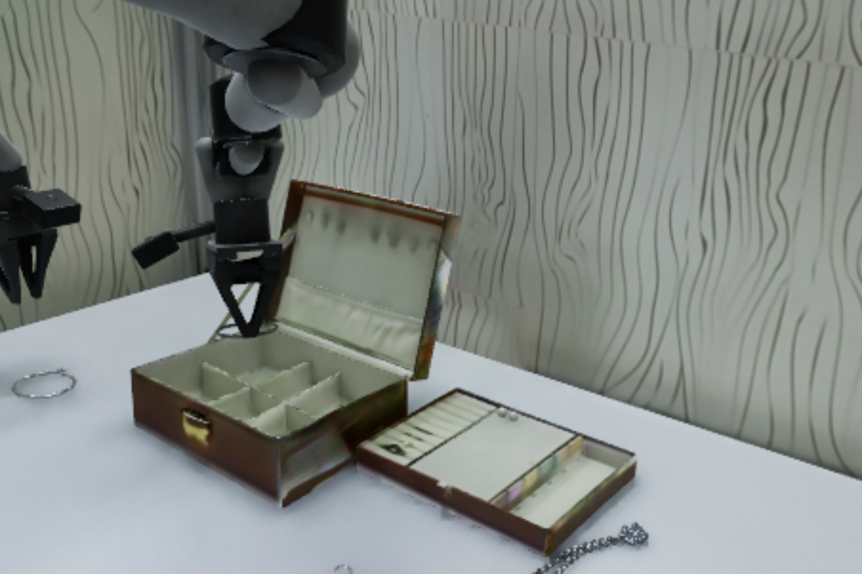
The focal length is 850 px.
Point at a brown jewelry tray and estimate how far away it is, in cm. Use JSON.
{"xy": [460, 431], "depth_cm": 83.3}
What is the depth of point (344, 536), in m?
0.71
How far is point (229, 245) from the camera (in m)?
0.86
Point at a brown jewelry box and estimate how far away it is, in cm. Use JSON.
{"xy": [313, 378], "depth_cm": 94.8}
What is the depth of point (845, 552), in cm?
71.4
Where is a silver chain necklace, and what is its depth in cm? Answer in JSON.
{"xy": [632, 534], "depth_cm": 71.5}
